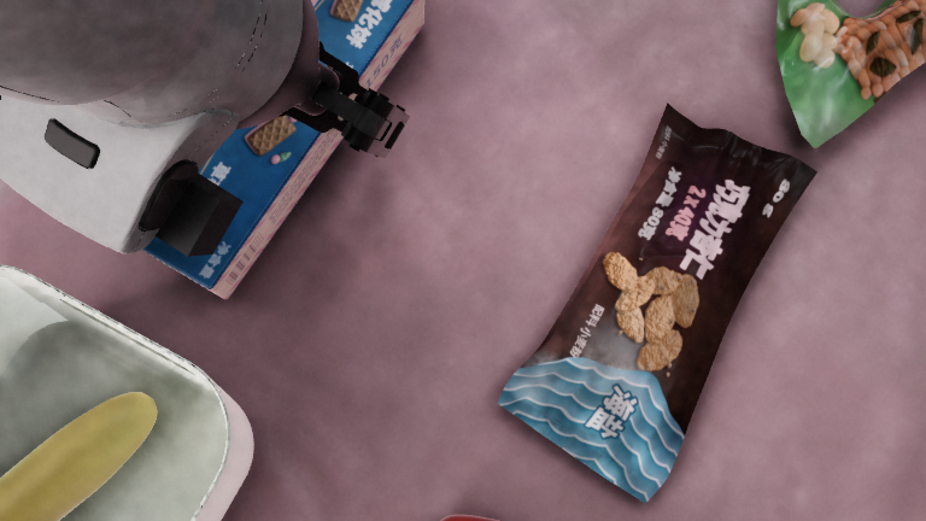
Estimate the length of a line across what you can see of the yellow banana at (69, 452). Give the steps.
True size ≈ 3.6 cm
Endpoints: (54, 433), (99, 488)
Apparent size = sqrt((99 - 54)^2 + (488 - 433)^2) = 71 px
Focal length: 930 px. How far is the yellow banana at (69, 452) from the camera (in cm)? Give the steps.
Depth = focal length * true size / apparent size = 930 * 3.6 / 71 = 47.2 cm
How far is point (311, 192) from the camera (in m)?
0.548
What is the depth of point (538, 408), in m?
0.512
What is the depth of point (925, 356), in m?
0.543
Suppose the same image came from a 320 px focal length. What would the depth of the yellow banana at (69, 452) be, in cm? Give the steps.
Depth = focal length * true size / apparent size = 320 * 3.6 / 71 = 16.2 cm
